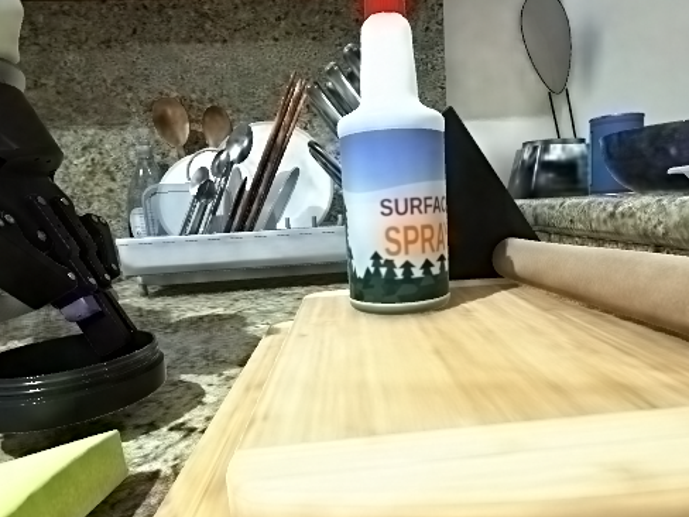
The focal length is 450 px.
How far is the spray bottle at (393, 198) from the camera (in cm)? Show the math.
Physical size ≈ 22.8 cm
Edges: (387, 11), (397, 314)
Apparent size = sqrt((397 - 387)^2 + (314 - 11)^2) = 303 px
Depth = focal length * physical size / apparent size = 450 * 22.8 / 303 = 33.9 cm
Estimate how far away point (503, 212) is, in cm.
49.6
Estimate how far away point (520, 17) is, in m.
1.080
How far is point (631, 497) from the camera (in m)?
0.137
